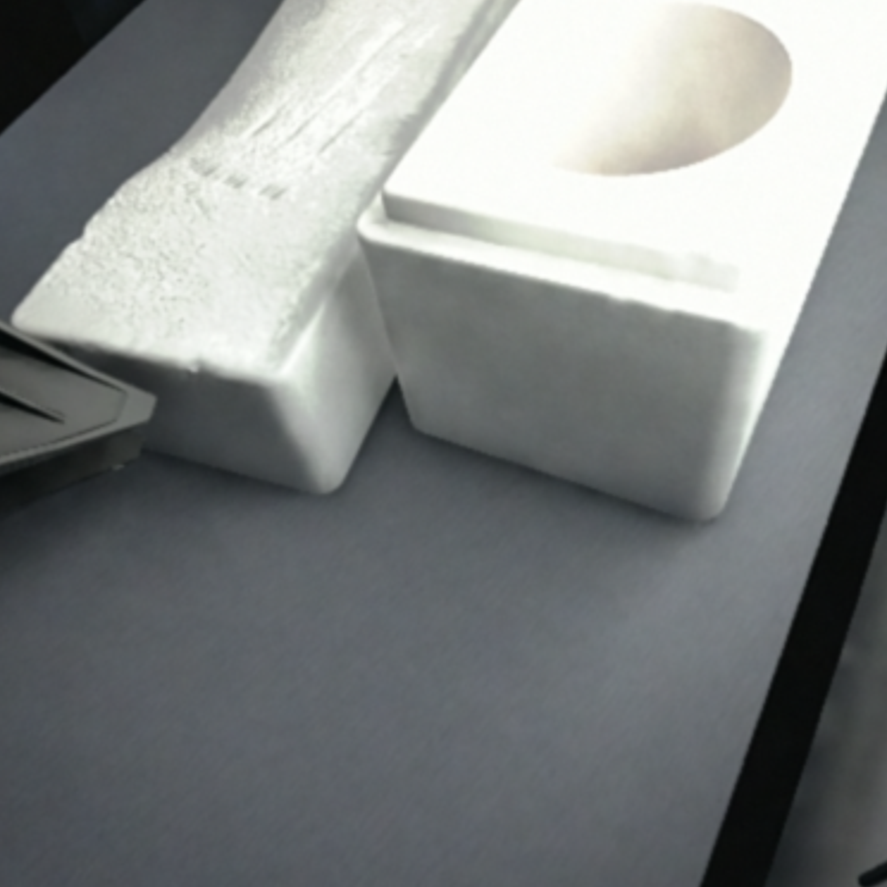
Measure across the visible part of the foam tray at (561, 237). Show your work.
Real span ≈ 13.7 cm
Edges: (467, 70), (836, 215)
Apparent span = √((836 - 467)² + (215 - 70)²) = 396 px
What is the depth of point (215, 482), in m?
0.375
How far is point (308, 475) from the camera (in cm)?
34.6
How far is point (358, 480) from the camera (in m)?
0.360
